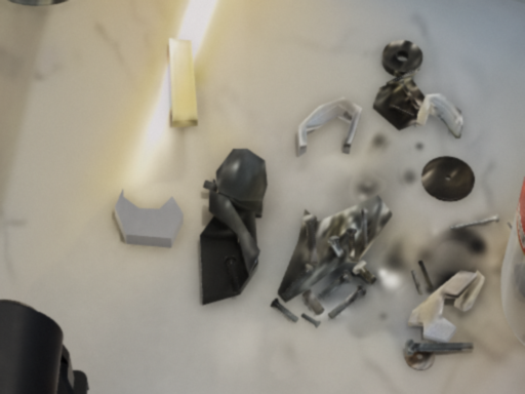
**Please determine how far apart the off-white angular fragment @ [432, 319] and the dark round disc @ [446, 164] are. Use centimetres. No need to be exact. Leave out the unit.**
13

**Tell me how wide the dark round disc is. Use centimetres. No need to be exact. Leave out the unit.**
4

**Please work out how wide the pale yellow bar is. Use centimetres. No need to be exact. Leave out the unit.**
2

